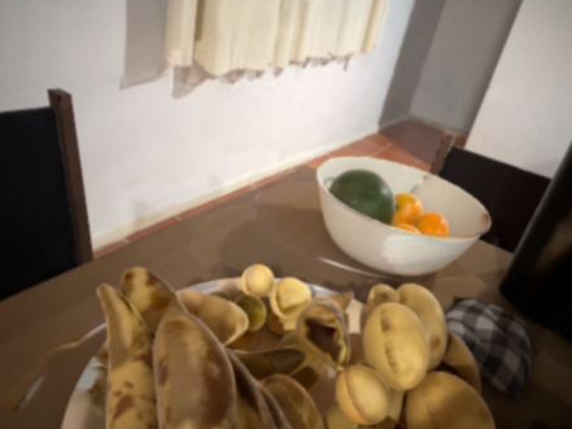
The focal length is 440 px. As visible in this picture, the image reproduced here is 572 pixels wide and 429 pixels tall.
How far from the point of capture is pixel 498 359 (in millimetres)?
463

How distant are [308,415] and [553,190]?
1.476ft

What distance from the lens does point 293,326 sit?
429mm

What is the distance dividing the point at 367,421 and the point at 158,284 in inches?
6.15

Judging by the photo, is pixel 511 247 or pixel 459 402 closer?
pixel 459 402

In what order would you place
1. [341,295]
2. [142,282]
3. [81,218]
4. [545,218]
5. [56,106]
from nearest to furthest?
[142,282]
[341,295]
[545,218]
[56,106]
[81,218]

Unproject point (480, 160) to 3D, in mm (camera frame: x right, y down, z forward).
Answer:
(401, -112, 907)

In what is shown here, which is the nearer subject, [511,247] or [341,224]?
[341,224]

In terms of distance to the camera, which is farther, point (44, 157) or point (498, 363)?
point (44, 157)

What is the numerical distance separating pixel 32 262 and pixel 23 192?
118mm

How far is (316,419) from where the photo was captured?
0.277 meters

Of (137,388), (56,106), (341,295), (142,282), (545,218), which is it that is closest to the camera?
(137,388)

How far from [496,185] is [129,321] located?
83.6 centimetres

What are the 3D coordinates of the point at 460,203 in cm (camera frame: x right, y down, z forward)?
(26.9, -1.7, 68.1)

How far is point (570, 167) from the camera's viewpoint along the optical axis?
1.729 feet

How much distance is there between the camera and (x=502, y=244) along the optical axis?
91.4 cm

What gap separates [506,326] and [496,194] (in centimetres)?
46.3

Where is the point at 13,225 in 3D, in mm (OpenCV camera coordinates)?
(-408, 16, 668)

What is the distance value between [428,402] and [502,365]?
0.218 metres

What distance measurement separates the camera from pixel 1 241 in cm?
66.0

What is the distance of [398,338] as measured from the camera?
11.77 inches

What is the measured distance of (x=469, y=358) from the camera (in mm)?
366

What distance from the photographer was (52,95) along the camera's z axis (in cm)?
67.0
